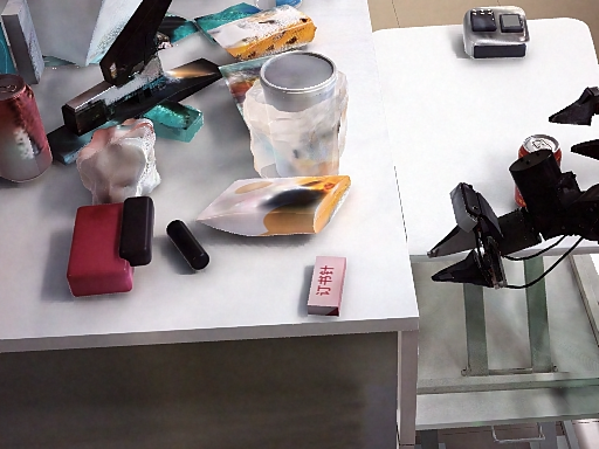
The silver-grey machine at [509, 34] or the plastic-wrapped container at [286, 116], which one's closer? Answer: the plastic-wrapped container
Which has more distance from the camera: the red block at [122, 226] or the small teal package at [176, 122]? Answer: the small teal package
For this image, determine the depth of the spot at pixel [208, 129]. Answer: 44.3 inches
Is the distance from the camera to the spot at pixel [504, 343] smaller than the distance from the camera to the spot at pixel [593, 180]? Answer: no
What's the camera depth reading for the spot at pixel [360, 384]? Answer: 36.8 inches
